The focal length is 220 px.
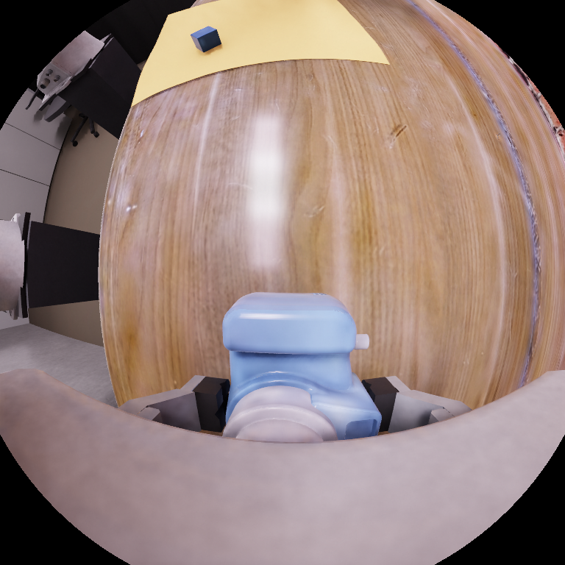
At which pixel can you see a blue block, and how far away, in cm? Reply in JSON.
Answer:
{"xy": [215, 42], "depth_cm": 14.0}

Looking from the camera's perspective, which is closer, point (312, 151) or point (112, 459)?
point (112, 459)

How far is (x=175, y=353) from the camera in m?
0.159

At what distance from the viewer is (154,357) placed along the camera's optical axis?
0.160 m

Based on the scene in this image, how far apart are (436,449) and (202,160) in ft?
0.675

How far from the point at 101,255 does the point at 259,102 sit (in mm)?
205

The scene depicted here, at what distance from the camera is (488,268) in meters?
0.141

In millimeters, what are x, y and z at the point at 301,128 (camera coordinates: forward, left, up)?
(149, -16, 125)

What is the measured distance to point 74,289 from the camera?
0.288 metres

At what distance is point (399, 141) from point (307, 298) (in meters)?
0.172

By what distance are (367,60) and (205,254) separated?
0.269 m

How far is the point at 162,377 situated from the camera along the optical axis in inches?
6.31

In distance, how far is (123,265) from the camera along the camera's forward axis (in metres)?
0.160

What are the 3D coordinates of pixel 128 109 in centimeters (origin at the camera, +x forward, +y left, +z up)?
(35.9, 41.4, 46.3)

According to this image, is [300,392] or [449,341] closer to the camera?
[300,392]

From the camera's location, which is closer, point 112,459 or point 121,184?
point 112,459

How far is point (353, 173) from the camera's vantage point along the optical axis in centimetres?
14.7

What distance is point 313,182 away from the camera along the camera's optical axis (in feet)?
0.490
